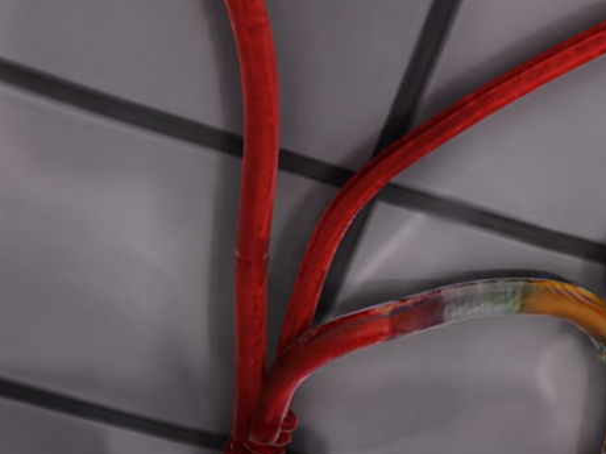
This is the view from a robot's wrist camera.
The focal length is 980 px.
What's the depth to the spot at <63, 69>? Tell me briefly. The camera is 9.7 centimeters from the spot at <63, 69>.
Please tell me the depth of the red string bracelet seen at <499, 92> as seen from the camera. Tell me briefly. Roughly 9.4 centimeters.
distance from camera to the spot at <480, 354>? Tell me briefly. The camera is 11.4 centimeters from the spot at <480, 354>.
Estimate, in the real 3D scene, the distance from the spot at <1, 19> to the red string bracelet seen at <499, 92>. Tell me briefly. Just about 4.9 centimeters.
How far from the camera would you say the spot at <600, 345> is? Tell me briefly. About 10.9 centimeters.
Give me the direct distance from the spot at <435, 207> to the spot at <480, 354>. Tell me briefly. It's about 2.1 centimeters.
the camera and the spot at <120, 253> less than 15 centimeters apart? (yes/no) yes
